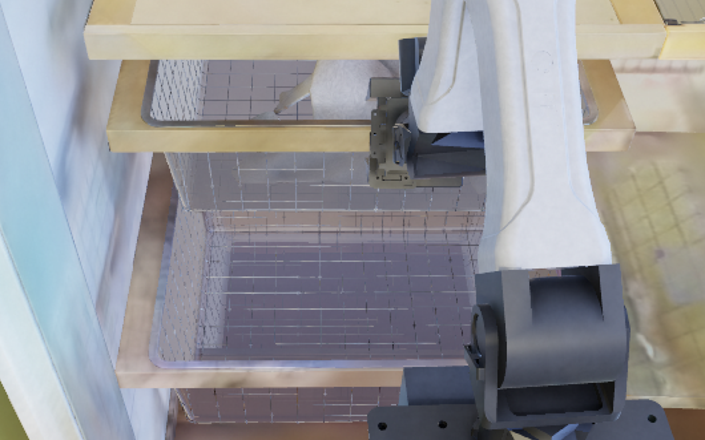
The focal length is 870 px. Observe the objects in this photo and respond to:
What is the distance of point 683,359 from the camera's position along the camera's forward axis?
125.8 cm

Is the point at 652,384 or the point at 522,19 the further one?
the point at 652,384

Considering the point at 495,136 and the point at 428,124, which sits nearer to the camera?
the point at 495,136

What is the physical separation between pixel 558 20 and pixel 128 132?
60.0 cm

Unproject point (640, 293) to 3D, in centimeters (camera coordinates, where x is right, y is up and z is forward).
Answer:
(43.6, -11.1, 133.8)

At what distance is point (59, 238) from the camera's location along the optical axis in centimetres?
79.1

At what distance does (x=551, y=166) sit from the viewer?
0.48 metres

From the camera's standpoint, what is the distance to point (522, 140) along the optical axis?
487 millimetres

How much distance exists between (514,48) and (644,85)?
1.15 metres

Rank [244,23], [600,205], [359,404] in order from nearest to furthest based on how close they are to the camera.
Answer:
[244,23] < [359,404] < [600,205]

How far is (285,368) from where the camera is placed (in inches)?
40.10

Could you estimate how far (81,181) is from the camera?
41.13 inches

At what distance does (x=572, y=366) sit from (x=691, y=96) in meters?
1.23

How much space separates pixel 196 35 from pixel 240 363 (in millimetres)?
385

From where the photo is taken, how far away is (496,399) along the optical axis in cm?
49.4

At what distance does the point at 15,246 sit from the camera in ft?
2.24

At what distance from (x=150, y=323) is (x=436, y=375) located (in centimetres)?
54.1

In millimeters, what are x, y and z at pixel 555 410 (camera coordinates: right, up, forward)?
(118, -111, 510)

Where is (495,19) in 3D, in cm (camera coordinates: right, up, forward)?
(8.1, 11.4, 49.6)

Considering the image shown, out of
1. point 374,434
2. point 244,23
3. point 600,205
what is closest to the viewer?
point 374,434

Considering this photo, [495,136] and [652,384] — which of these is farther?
[652,384]

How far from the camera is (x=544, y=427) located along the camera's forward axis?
508mm

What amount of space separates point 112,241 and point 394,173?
48.9 centimetres
